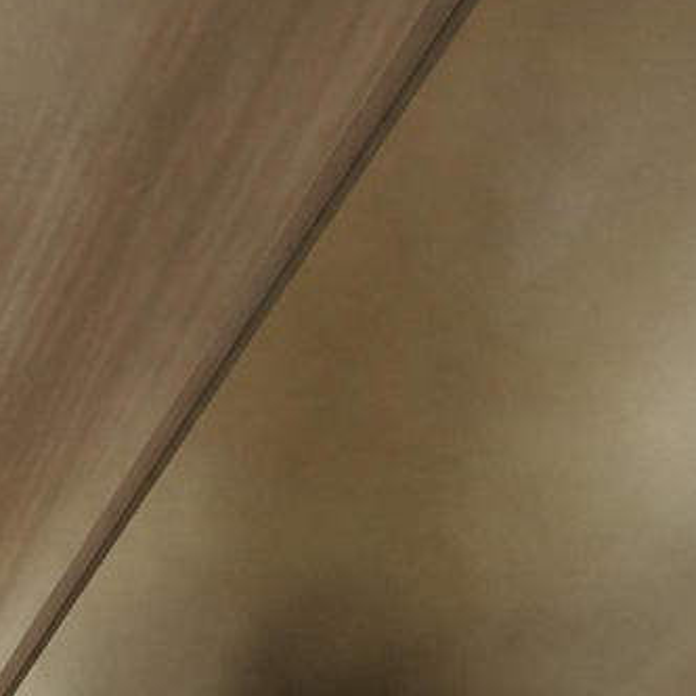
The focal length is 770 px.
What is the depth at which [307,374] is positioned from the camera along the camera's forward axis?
0.08 metres

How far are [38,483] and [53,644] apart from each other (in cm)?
16.0

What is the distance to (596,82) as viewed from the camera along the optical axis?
69 mm

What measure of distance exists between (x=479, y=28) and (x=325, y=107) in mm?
134

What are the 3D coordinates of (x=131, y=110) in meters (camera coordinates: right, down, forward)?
(-0.052, -0.056, 0.197)

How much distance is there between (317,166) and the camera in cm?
20.3

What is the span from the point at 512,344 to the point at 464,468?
0.054 feet

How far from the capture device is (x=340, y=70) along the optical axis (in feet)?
0.63

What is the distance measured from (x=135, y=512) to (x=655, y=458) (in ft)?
0.20

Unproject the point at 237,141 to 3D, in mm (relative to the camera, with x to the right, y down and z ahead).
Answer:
(-27, -49, 200)

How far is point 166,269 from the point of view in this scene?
8.49 inches

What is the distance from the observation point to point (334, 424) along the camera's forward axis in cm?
8.5

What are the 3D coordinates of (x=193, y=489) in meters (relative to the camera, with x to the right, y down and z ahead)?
(-0.018, 0.017, 0.090)

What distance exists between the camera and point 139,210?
208 millimetres

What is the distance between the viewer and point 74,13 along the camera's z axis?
0.614 feet

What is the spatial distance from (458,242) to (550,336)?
15 millimetres

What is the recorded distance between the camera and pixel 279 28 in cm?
18.9
